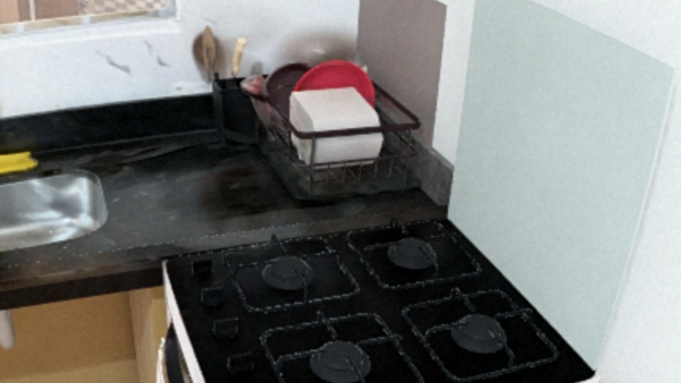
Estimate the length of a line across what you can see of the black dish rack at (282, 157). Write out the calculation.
True size ≈ 43.9 cm
Edge pixels: (222, 140), (410, 140)
Apparent size = 410 - 222 = 188 px
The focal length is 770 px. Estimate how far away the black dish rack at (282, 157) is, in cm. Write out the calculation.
Depth = focal length * true size / apparent size = 770 * 43.9 / 188 = 179.8 cm
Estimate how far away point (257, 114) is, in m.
1.776
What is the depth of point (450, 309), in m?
1.281
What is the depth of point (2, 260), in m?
1.416
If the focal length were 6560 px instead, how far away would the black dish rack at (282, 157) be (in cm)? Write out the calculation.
Depth = focal length * true size / apparent size = 6560 * 43.9 / 188 = 1531.8 cm
